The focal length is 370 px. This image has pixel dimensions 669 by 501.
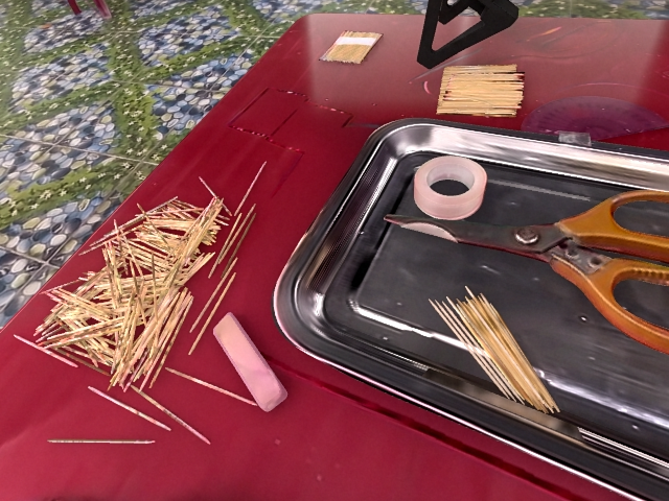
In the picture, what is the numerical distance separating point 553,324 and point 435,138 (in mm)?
163

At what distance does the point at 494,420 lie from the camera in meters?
0.163

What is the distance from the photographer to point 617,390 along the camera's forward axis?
0.576ft

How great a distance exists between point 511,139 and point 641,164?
3.15 inches

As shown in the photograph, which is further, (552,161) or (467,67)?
(467,67)

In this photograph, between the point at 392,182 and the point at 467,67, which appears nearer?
the point at 392,182

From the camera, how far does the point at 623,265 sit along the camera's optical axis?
0.653 feet

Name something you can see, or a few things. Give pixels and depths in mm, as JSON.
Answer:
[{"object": "pink block", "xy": [273, 394], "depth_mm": 192}, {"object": "orange handled scissors", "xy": [592, 269], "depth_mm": 206}, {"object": "plain stick panel", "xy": [492, 89], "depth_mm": 331}]

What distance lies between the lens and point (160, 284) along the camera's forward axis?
0.251 metres

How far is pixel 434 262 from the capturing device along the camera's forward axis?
23.4cm

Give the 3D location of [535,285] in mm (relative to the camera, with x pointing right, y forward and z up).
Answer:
(116, 214, -20)

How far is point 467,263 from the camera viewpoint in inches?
9.03

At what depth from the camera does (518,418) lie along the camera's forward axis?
0.532ft

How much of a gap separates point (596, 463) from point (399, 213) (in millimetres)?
170

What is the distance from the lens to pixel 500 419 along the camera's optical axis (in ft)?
0.534

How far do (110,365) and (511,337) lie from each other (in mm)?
234

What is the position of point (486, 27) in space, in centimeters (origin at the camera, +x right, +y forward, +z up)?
(11.1, 27.0, 16.3)
